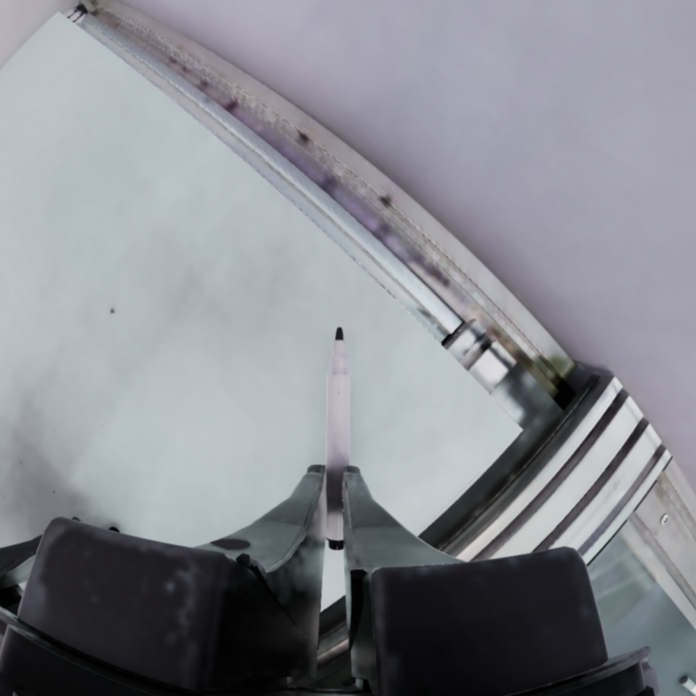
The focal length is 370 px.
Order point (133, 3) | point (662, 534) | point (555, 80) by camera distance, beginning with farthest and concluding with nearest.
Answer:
point (133, 3), point (662, 534), point (555, 80)

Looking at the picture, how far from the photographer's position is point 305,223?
0.21 metres

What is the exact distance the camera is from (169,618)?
0.95 inches

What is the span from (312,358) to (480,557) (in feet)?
0.54

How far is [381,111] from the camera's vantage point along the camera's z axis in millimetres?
184

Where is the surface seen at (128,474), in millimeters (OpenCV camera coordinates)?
(-145, 85, 207)

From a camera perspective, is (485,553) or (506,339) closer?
(485,553)

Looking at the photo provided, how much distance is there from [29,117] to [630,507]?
0.62m

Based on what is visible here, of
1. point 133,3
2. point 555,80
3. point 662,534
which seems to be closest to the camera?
point 555,80

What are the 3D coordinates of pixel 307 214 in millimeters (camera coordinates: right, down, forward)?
(-26, -85, 226)

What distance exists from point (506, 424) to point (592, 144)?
6.12 inches

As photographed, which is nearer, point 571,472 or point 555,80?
point 555,80

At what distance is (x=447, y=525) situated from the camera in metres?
0.21

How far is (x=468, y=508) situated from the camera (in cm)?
21.5

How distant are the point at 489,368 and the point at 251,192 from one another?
0.18m

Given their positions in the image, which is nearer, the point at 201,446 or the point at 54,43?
the point at 201,446

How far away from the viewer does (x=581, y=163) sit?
107 mm

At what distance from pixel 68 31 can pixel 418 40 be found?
0.44m

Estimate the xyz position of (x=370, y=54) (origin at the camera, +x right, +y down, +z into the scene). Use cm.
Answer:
(1.1, -14.4, 14.2)

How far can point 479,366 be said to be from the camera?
8.60 inches

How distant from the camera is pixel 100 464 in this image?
0.21 metres

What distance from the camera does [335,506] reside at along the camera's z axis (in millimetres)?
133

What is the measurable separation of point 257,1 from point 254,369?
22.8 cm
